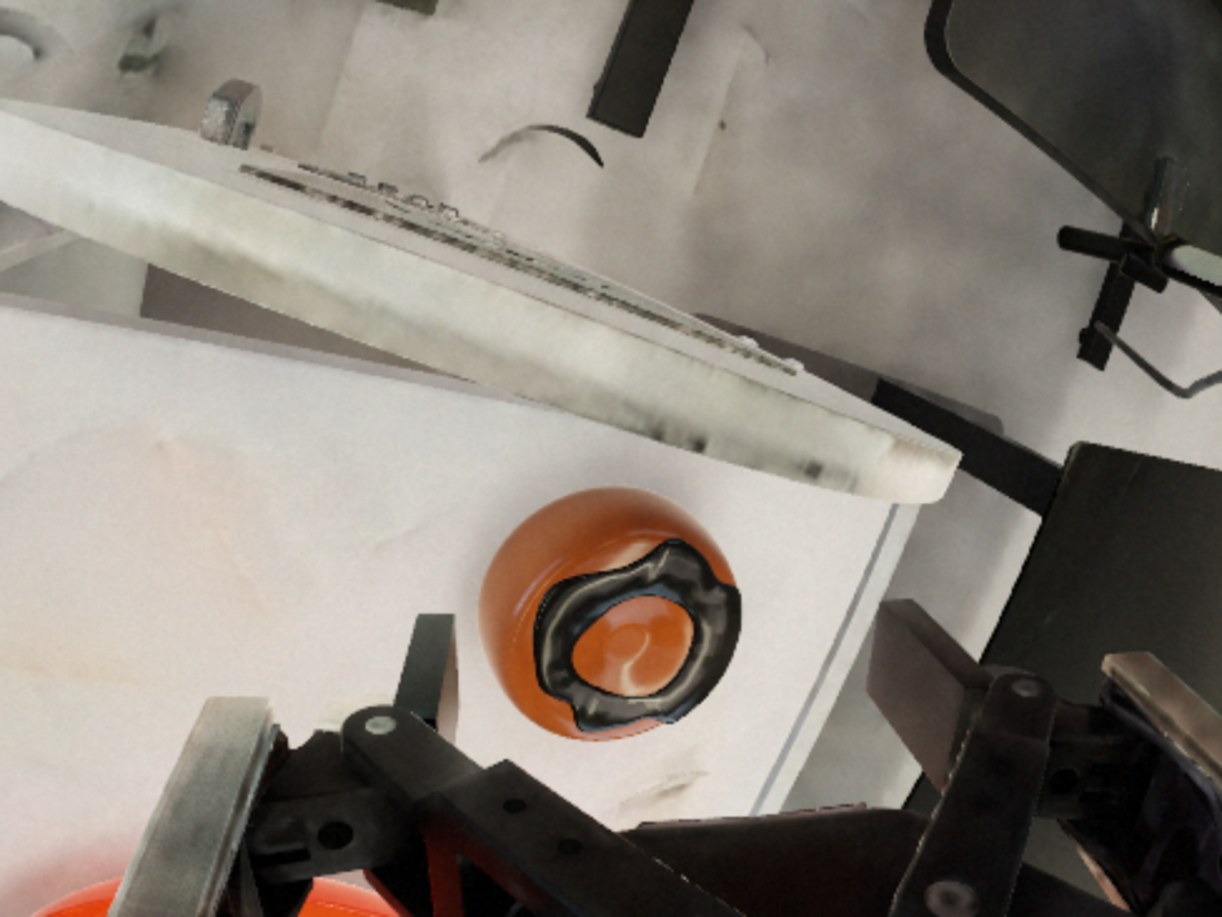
Estimate how far from the lens the brown toy donut is. Give it in inches.
6.6 inches

Quick check: width of the brown toy donut? Give it in inches.
2.2 inches

What depth does the camera see the long white panel at pixel column 607, row 339 at? Give it in inches.
4.9 inches

Could you work out the distance between the brown toy donut at pixel column 557, row 600 and the long white panel at pixel column 607, row 339? Give it in inches.
2.5 inches

